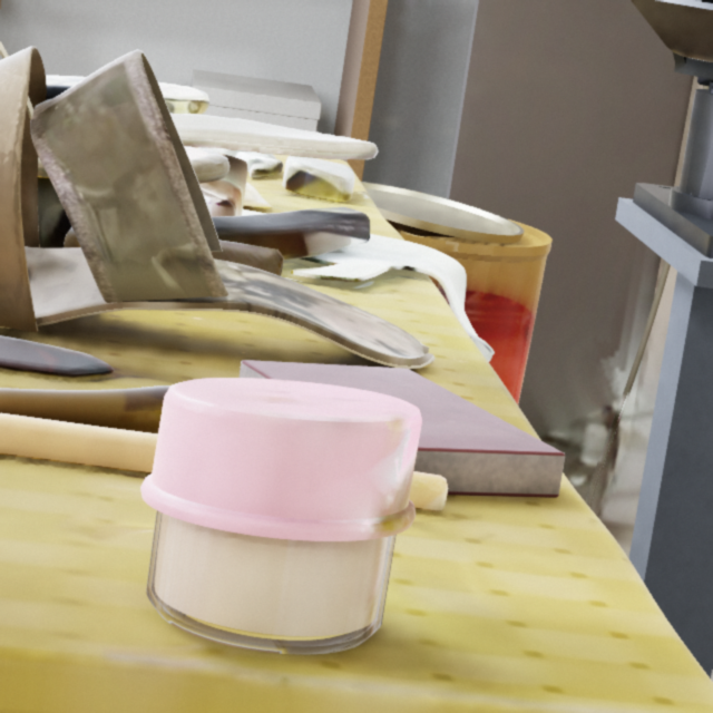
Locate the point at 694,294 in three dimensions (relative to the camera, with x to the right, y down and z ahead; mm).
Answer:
(164, -30, 1137)

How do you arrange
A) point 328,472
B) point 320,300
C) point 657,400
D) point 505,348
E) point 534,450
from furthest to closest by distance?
point 505,348 → point 657,400 → point 320,300 → point 534,450 → point 328,472

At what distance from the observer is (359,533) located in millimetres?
467

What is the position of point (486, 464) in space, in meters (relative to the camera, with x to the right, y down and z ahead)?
(0.035, 0.029, 0.631)

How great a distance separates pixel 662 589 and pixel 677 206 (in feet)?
0.626

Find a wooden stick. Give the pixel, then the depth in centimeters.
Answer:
(100,448), 60.3 centimeters

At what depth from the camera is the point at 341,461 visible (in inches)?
18.21

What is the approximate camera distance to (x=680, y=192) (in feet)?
3.742

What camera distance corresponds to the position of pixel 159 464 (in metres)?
0.479

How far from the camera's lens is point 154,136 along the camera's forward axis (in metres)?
0.752

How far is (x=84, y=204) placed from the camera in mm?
750

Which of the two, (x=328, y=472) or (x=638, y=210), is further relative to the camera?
(x=638, y=210)

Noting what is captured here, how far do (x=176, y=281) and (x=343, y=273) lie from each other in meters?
0.199

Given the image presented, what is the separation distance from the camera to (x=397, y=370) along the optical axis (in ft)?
2.369

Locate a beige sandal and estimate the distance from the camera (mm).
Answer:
(111, 177), 752 mm

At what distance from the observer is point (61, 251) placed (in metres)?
0.821

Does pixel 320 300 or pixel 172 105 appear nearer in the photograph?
pixel 320 300

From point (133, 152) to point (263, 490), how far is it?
309mm

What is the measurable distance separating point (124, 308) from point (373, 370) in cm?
9.5
